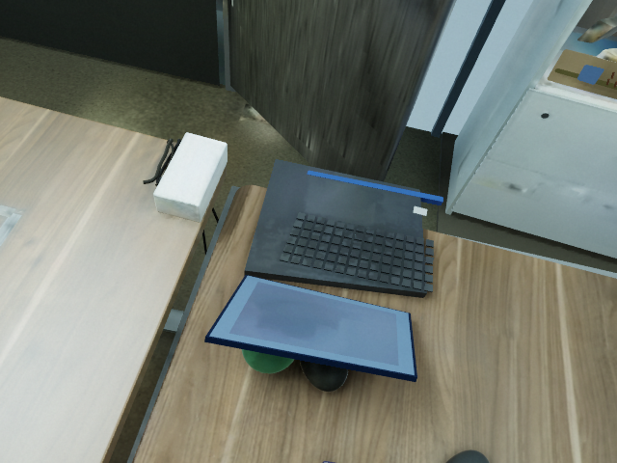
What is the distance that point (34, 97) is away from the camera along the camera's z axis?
2.08 metres

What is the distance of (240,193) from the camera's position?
0.85 meters

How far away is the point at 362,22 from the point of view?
137.2 cm

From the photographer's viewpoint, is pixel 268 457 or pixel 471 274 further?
pixel 471 274

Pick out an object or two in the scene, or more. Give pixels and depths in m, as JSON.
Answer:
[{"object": "white power box", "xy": [174, 193], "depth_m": 0.725}]

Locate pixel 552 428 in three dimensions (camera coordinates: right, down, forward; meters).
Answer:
(0.351, 0.284, 0.683)

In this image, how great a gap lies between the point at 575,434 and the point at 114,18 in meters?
2.19

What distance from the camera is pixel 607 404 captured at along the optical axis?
713 mm

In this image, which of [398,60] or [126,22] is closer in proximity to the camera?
[398,60]

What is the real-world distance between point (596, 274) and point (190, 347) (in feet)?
2.32

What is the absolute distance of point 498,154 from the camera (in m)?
1.62

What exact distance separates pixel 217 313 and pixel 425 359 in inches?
12.75

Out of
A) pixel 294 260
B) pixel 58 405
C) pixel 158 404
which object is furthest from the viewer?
pixel 294 260

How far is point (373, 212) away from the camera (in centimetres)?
84.1

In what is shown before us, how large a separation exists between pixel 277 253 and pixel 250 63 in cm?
142.5

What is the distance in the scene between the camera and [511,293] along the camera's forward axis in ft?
2.63

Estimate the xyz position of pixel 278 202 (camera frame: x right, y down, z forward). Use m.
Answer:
(-0.053, -0.051, 0.830)

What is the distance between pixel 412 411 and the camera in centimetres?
67.4
